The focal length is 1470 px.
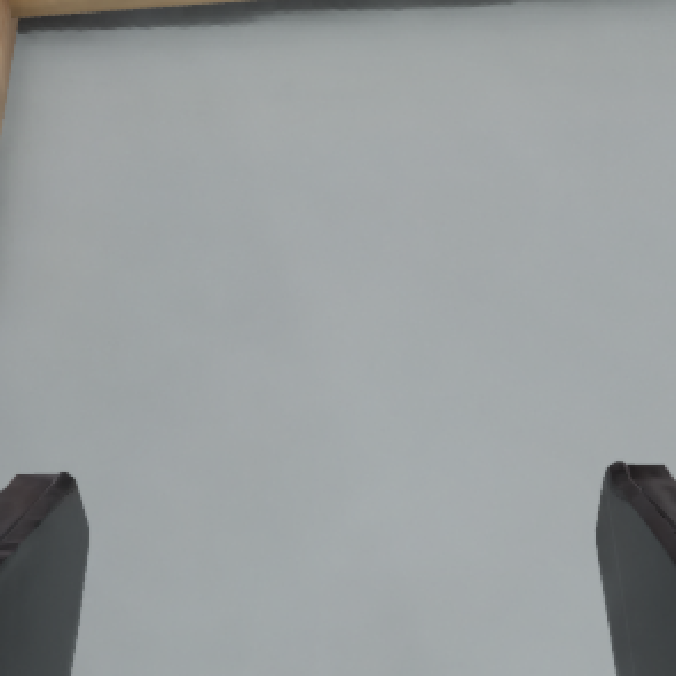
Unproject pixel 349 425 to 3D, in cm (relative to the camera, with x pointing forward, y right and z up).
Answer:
(39.5, 0.3, -2.3)

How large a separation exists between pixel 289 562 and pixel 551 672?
7.0 centimetres

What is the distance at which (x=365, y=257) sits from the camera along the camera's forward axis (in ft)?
1.421

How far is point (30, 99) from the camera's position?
1.580 ft

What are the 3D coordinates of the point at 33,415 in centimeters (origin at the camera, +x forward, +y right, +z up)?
(40.1, -8.3, -2.1)

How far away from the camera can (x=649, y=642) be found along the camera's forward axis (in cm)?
12.8

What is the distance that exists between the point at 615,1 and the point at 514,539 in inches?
8.60

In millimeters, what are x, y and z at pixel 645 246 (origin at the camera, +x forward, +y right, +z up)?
(432, 90, 27)

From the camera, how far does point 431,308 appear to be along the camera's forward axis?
0.420 m

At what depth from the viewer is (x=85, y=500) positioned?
1.256ft

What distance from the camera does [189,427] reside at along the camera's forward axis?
0.396m

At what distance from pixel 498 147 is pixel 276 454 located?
0.133 m

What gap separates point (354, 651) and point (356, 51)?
220 mm

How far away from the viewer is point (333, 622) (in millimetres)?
358

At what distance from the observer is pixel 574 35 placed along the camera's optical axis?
493 mm

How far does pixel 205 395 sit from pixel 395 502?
6.3 cm

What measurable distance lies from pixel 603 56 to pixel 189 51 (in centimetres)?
13.8

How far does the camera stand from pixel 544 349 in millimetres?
409
